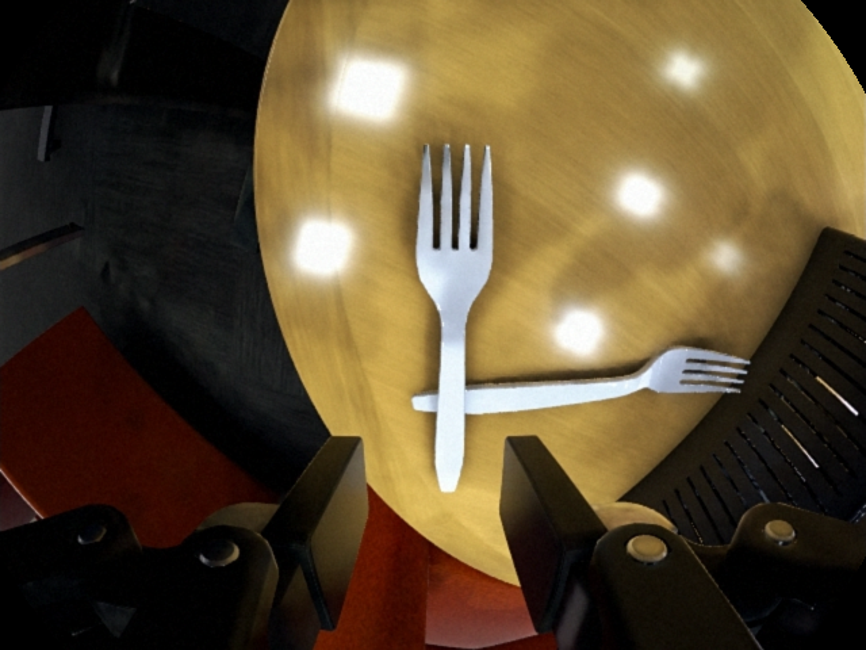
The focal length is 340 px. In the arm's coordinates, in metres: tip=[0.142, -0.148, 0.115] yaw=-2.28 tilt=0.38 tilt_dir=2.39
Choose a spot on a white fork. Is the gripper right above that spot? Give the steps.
White fork: at (467, 271)
Going straight down, the gripper lands at: (437, 337)
Gap right in the picture ≈ 0.009 m
Gap up in the picture ≈ 0.028 m
Picture right, in the arm's axes = (cos(yaw), sin(yaw)) = (cos(-2.28), sin(-2.28)) = (-0.651, -0.759)
Picture up, in the arm's axes = (-sin(yaw), cos(yaw)) = (0.759, -0.651)
Move = gap right × picture right + gap up × picture up = 0.009 × (-0.651, -0.759) + 0.028 × (0.759, -0.651) = (0.015, -0.025) m
Goal = tip + move = (0.142, -0.148) + (0.015, -0.025) = (0.157, -0.173) m
Length of the move = √(0.015² + (-0.025)²) = 0.029 m
Lined up (within 0.02 m)? 0.029 ≥ 0.02, so no
